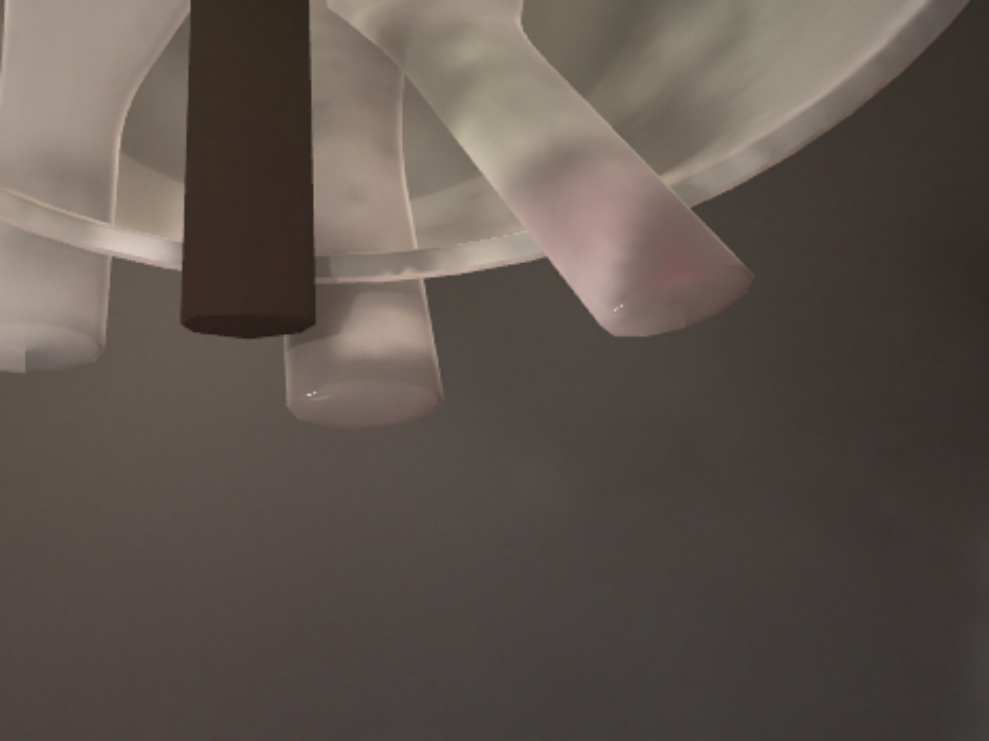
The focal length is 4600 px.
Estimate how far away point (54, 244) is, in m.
0.482
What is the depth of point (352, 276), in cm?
47.7
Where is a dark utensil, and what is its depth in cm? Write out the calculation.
Location: (248, 66)
Edge pixels: (186, 158), (313, 158)
Size in the image = 313 - 186 = 127 px
Physical size ≈ 1.3 cm
Depth = focal length · physical size / size in the image = 4600 · 1.3 / 127 = 47.1 cm
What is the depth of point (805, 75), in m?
0.510
